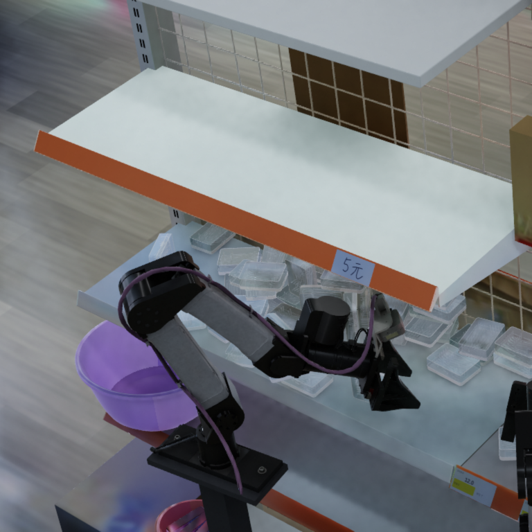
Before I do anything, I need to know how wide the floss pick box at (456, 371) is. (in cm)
My estimate is 5 centimeters.
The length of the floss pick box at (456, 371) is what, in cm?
That's around 8 centimeters.
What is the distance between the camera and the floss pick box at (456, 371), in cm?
289 centimeters.
